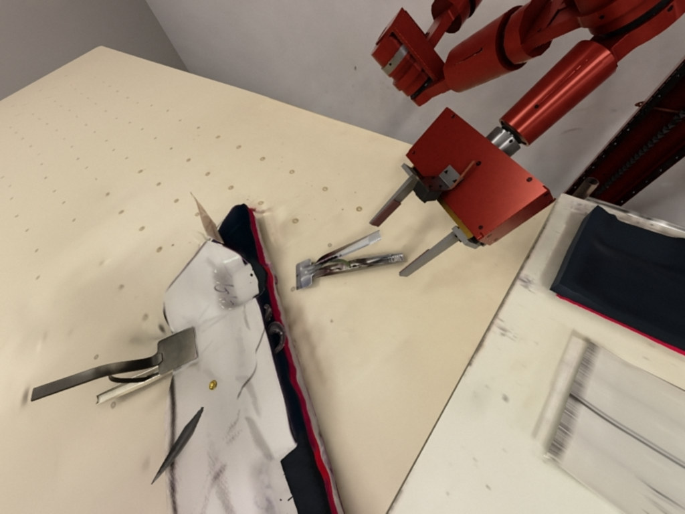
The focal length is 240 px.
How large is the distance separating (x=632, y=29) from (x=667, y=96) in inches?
25.07

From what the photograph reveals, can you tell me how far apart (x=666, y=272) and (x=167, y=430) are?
0.675 m

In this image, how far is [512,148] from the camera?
0.256 metres

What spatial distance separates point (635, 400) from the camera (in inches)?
10.96

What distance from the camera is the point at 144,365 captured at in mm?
340

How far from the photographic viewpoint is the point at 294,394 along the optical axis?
0.302 metres

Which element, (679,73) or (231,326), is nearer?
(231,326)

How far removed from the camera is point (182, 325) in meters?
0.372

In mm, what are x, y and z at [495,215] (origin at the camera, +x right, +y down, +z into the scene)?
(159, -43, 248)

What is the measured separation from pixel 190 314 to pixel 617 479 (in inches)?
22.07

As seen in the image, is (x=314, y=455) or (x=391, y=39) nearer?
(x=314, y=455)

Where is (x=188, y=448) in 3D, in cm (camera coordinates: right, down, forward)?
(-17.9, 22.2, 27.7)

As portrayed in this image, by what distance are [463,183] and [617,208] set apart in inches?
13.48

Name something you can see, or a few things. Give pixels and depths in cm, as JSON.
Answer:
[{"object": "silver clamp", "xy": [306, 268], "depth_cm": 42.0}, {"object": "metal clamp", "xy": [182, 347], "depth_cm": 35.3}, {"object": "dark fabric strip", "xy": [618, 270], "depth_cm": 32.3}]

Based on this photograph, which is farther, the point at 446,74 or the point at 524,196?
the point at 446,74

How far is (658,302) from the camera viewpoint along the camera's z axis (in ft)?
0.980

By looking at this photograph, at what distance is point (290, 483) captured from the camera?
10.35 inches

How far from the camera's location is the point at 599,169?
2.374 ft
